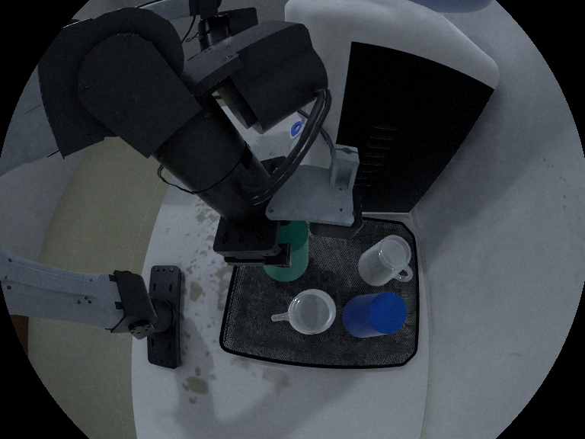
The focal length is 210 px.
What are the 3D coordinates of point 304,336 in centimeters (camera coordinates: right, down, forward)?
(2.0, 19.5, 30.5)

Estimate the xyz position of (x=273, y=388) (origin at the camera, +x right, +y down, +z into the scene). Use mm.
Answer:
(-33, 283, 264)

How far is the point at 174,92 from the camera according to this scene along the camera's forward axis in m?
0.064

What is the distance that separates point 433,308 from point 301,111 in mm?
414

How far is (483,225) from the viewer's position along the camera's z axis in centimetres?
20.9

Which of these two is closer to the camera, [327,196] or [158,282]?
[327,196]

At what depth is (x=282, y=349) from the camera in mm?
294

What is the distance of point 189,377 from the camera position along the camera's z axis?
0.264 m

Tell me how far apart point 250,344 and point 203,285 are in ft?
0.463

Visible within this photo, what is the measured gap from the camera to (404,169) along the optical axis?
0.288 metres

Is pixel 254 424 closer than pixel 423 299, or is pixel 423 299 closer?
pixel 254 424

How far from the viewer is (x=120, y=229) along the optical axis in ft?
3.956

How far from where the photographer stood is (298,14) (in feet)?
0.461

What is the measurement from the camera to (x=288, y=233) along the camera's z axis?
0.795 feet

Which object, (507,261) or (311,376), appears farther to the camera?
(311,376)

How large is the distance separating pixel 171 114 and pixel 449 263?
0.413m

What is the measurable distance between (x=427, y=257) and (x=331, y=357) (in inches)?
10.72
